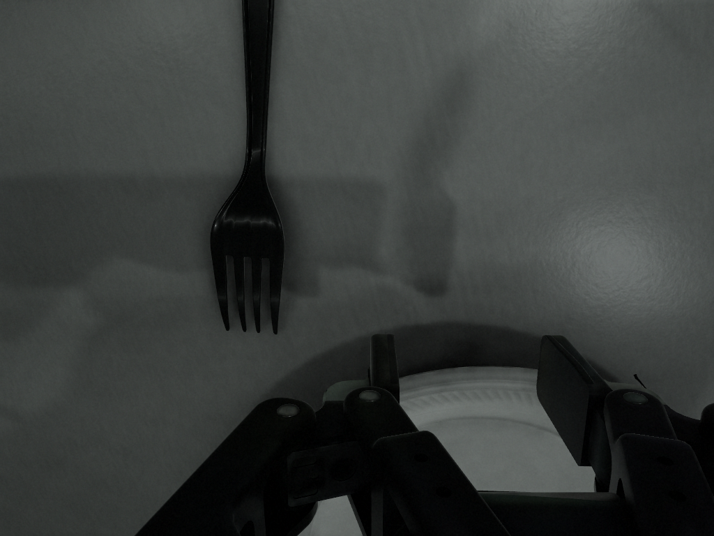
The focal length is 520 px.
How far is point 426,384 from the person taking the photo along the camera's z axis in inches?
7.70

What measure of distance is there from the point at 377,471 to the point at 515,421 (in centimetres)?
14.8

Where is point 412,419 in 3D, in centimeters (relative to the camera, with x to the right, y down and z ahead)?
(2.3, 6.2, 21.5)

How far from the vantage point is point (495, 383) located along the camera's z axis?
0.194m

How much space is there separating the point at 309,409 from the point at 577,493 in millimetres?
55

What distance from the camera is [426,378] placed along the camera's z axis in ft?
0.643

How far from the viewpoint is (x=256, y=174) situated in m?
0.198

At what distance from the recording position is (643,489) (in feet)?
0.274

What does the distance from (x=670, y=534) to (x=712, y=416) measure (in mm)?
50

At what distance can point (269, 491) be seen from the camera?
0.117 metres

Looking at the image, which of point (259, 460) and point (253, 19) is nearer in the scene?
point (259, 460)

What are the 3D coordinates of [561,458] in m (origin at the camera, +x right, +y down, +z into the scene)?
(0.091, 0.084, 0.232)

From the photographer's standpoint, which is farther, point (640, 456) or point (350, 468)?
point (350, 468)

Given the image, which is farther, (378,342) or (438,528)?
(378,342)

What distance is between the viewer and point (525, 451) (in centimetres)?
23.2

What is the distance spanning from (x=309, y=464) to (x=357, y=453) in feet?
0.035

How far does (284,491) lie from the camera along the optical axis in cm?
11.5
